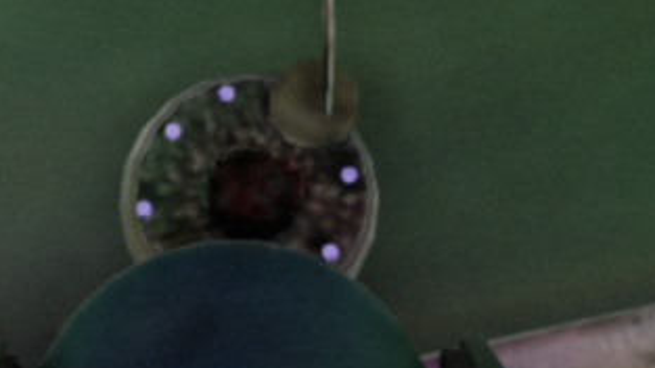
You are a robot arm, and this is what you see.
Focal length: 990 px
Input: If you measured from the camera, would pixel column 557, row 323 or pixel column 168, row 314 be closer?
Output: Pixel column 168, row 314
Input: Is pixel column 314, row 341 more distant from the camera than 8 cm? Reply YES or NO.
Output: YES
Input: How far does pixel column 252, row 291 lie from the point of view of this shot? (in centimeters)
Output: About 13.3 cm
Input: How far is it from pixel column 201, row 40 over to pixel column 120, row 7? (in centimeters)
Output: About 2.0 cm
